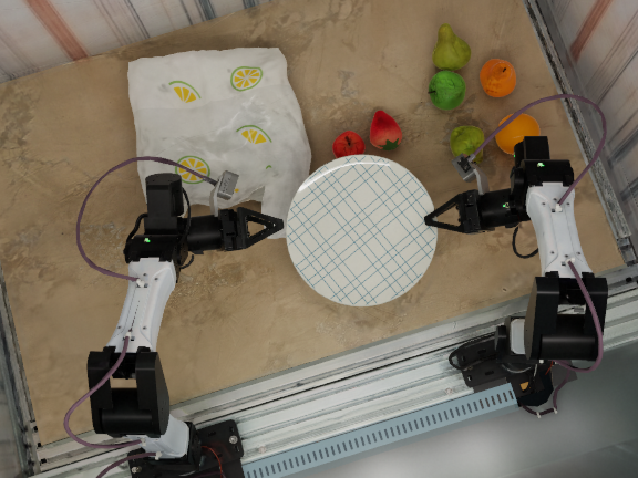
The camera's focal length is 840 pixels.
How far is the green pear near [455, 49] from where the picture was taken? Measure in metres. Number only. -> 1.55
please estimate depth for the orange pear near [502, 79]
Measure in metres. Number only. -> 1.53
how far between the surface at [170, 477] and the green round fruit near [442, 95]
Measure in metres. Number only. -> 0.84
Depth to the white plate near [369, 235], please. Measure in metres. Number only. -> 1.40
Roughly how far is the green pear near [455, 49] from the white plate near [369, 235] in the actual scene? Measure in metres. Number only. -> 0.41
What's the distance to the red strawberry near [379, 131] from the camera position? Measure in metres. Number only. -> 1.55
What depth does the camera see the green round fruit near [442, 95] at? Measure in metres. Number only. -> 1.55
